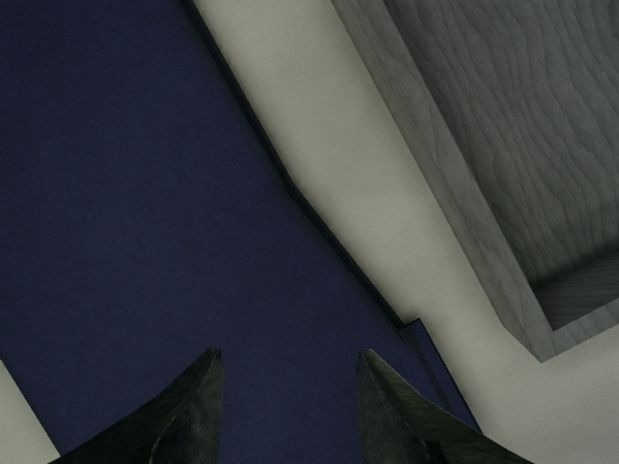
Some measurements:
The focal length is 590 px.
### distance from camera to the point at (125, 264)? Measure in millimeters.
215 mm.

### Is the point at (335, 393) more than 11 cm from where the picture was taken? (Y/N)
Y.

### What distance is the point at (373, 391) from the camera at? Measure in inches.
4.9 in.

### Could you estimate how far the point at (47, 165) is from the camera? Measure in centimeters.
21.0 cm.

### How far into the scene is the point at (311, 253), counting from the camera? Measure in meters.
0.215 m.

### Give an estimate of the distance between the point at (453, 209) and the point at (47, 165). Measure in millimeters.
142 mm.

